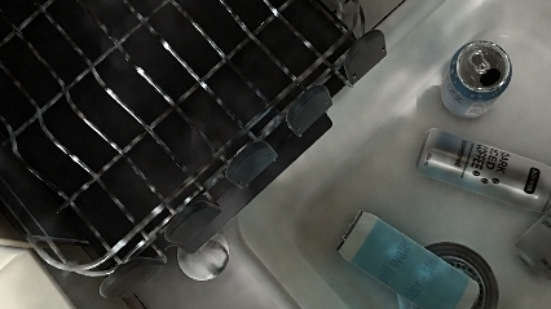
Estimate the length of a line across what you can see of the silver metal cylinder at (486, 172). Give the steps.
Real size ≈ 5.6 cm
Edge pixels: (479, 193), (495, 147)
Size in the image = √((495 − 479)² + (193 − 147)²) = 49 px
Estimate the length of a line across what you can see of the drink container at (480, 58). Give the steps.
Real size ≈ 6.3 cm
Edge pixels: (448, 65), (502, 92)
Size in the image = √((502 − 448)² + (92 − 65)²) = 60 px
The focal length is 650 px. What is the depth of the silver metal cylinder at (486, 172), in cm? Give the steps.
Distance = focal length × real size / size in the image = 650 × 5.6 / 49 = 74.3 cm
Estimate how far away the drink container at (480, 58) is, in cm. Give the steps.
Distance = focal length × real size / size in the image = 650 × 6.3 / 60 = 68.2 cm
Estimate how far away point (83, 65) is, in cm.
62.2
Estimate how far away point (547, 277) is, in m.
0.71
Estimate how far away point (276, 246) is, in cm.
68.7
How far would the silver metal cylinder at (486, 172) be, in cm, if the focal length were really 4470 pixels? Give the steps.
Distance = focal length × real size / size in the image = 4470 × 5.6 / 49 = 510.9 cm
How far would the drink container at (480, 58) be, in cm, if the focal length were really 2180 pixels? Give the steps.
Distance = focal length × real size / size in the image = 2180 × 6.3 / 60 = 228.9 cm
